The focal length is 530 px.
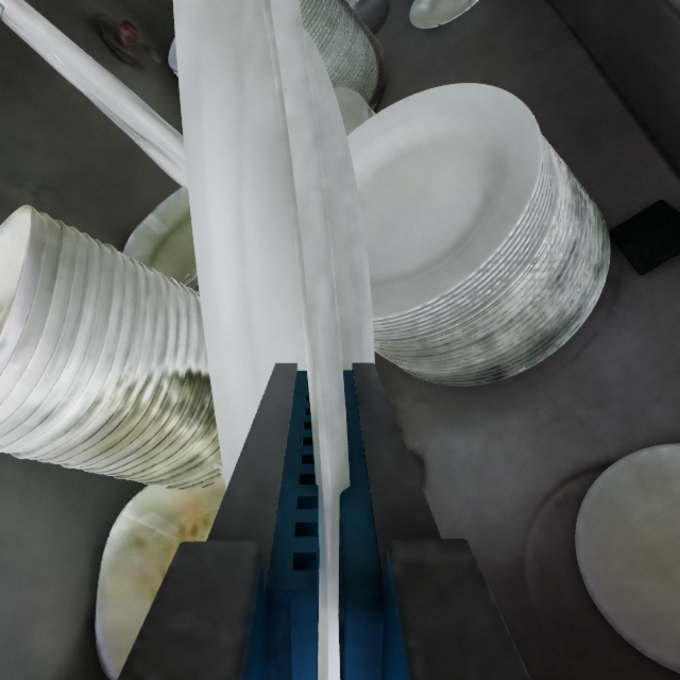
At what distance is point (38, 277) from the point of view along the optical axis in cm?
27.3

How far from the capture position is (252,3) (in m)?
0.135

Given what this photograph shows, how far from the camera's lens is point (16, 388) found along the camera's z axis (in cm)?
26.1

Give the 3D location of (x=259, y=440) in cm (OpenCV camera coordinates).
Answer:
(-0.9, 1.2, 6.1)

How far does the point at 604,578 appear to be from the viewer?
377 mm

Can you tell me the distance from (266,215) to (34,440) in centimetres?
21.9

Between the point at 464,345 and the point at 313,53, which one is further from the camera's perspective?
the point at 464,345

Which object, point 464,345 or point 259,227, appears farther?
point 464,345

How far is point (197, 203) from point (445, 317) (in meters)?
0.223

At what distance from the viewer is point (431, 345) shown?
442 mm

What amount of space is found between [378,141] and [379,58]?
0.361m

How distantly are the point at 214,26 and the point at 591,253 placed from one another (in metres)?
0.372

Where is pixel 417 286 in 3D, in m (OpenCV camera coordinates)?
(0.060, -0.042, 0.412)

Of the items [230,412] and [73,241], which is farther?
[73,241]

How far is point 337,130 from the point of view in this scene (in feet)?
0.333

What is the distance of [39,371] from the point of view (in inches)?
10.49

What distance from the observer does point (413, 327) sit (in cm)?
42.0
